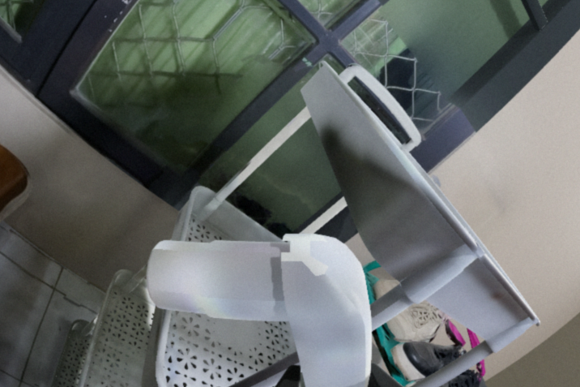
(1) Move the jaws to point at the white plastic storage cart at (x=377, y=173): how far each way?
Solution: right 1.6 in, up 1.4 in
(2) Please tell me the depth of the white plastic storage cart at (x=377, y=173) as seen from the camera.
Solution: about 9.3 in
